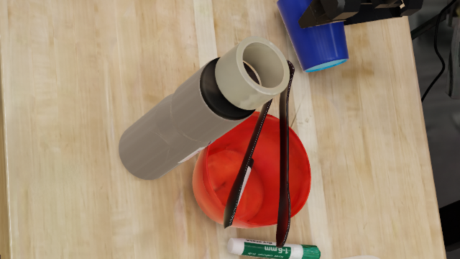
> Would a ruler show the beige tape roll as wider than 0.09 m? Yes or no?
no
